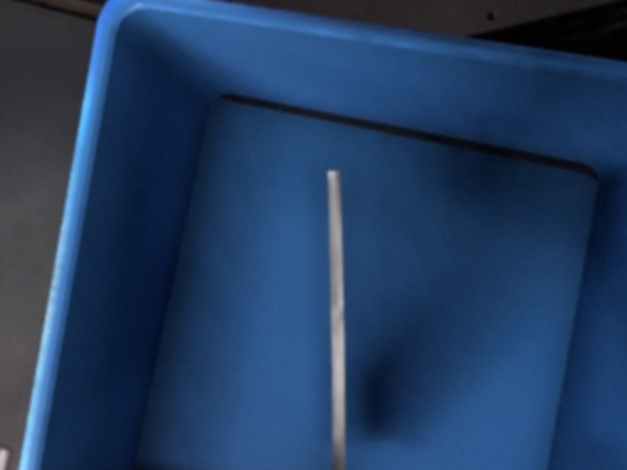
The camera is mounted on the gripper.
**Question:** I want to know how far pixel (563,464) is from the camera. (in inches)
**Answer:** 7.0 in from the camera.

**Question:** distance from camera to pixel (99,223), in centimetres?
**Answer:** Around 13.3 cm.

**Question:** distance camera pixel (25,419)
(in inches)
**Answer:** Pixel (25,419) sits about 7.7 in away.

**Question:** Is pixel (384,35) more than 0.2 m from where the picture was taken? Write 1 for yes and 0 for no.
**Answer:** 0

